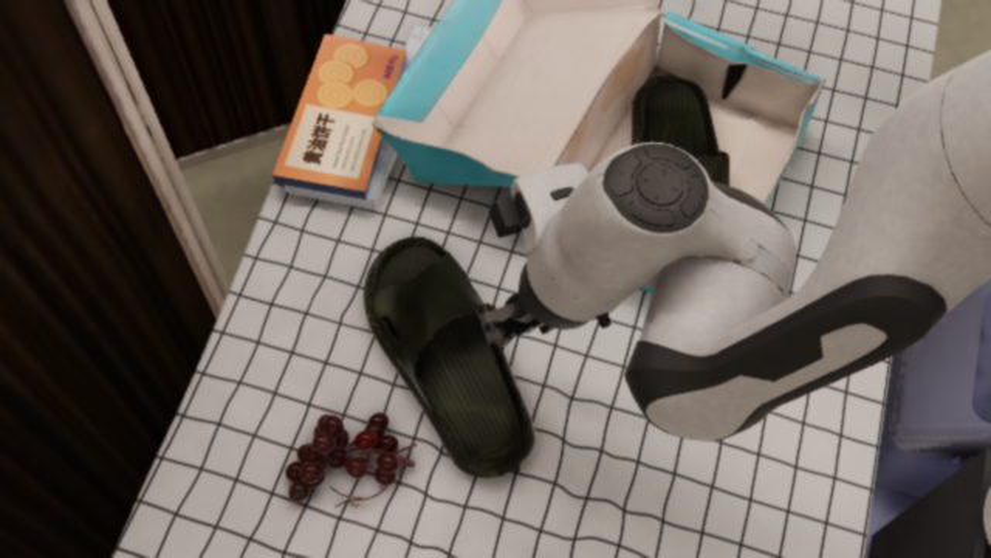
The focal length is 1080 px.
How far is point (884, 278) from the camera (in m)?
0.598
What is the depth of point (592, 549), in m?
1.037
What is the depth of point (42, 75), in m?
0.911
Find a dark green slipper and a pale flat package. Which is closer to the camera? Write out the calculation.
Dark green slipper: pixel (469, 392), depth ≈ 109.4 cm
Pale flat package: pixel (384, 157), depth ≈ 121.4 cm
Depths: 109.4 < 121.4
Closer to the camera: dark green slipper
